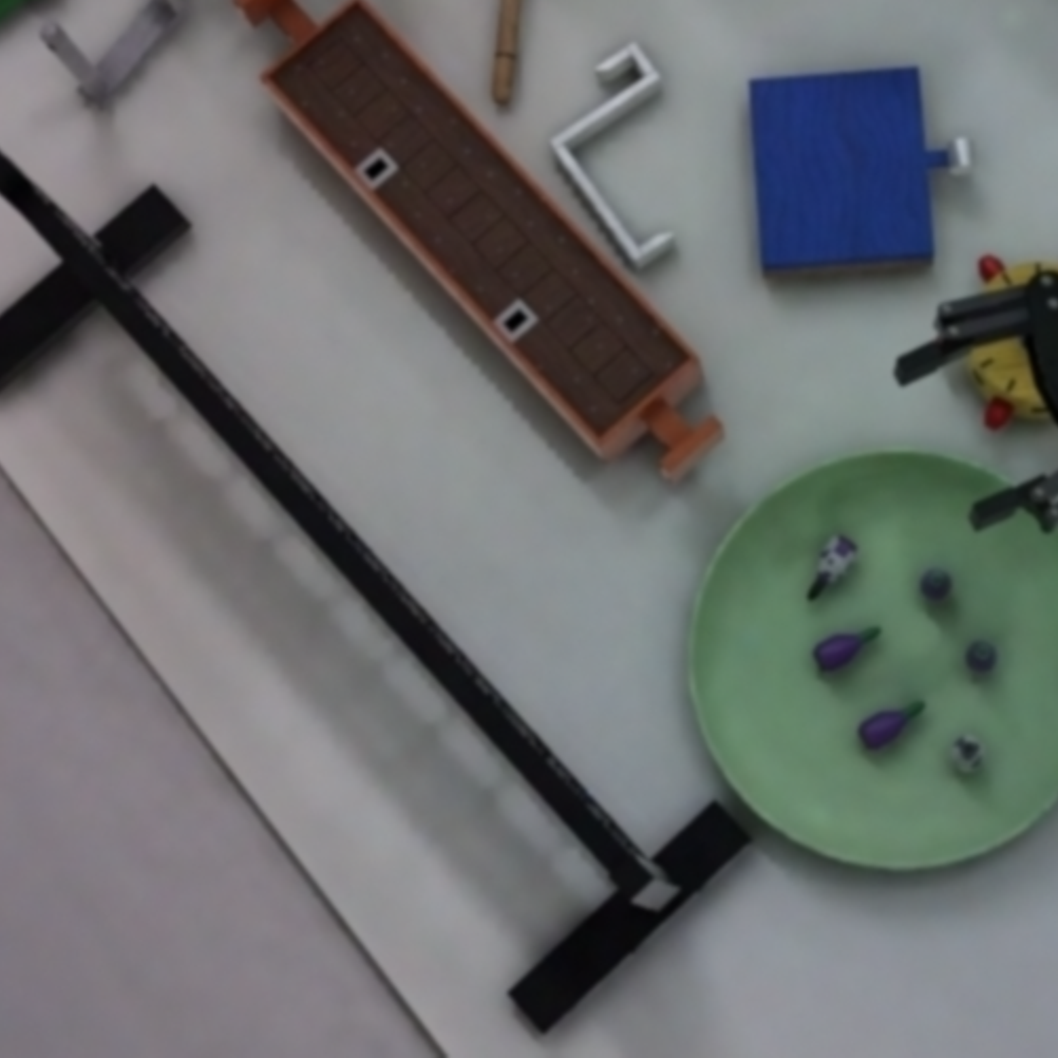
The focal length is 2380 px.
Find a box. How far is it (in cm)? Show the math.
Position in the image: (852, 167)
Edges: (756, 178), (975, 162)
Apparent size = √((975 - 756)² + (178 - 162)²) = 220 px
Real size ≈ 10.6 cm
Depth = focal length × real size / apparent size = 2380 × 10.6 / 220 = 114.7 cm
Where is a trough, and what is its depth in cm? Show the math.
Position in the image: (512, 292)
Edges: (426, 265), (527, 173)
Apparent size = √((527 - 426)² + (265 - 173)²) = 137 px
Real size ≈ 6.6 cm
Depth = focal length × real size / apparent size = 2380 × 6.6 / 137 = 114.7 cm
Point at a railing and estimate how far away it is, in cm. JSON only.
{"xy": [36, 315], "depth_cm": 117.2}
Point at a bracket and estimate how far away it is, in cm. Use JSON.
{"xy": [560, 146], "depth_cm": 117.8}
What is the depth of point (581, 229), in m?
1.184
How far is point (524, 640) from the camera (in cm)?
114.0
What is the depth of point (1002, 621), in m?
1.129
